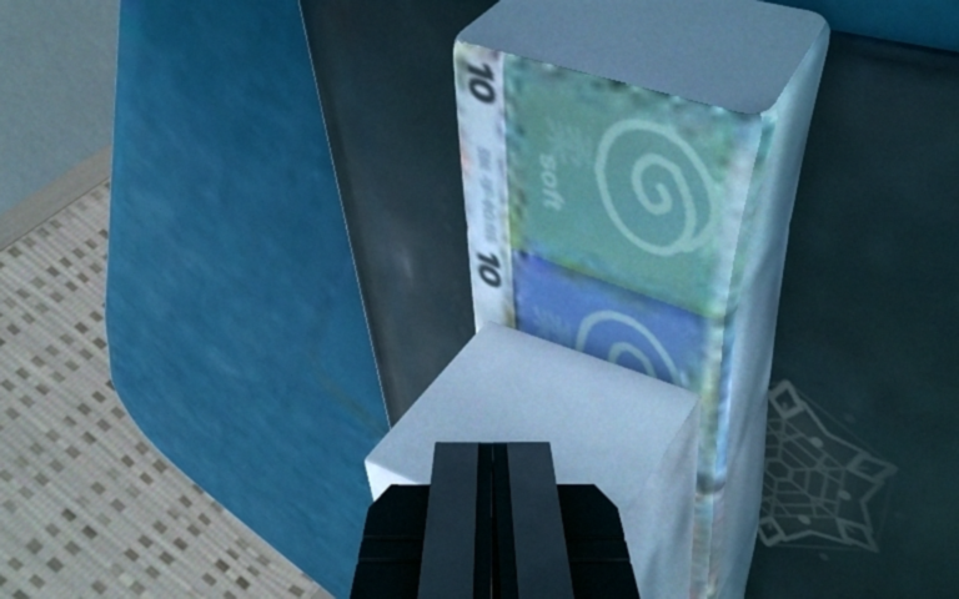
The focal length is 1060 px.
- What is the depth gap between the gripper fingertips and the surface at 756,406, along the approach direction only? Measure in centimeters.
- 15.0cm.
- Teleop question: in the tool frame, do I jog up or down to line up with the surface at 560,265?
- Down.
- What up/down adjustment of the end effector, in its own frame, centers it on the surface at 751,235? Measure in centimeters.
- Up by 0.3cm.
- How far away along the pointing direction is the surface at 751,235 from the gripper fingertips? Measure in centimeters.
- 10.7cm.
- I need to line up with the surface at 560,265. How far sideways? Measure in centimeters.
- Right by 1.8cm.
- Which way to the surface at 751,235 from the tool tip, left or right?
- Right.
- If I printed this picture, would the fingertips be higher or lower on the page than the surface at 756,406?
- Lower.
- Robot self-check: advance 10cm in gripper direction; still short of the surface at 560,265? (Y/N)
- Y.
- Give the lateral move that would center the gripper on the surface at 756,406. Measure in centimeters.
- Right by 7.2cm.
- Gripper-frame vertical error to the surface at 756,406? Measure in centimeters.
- Down by 5.9cm.
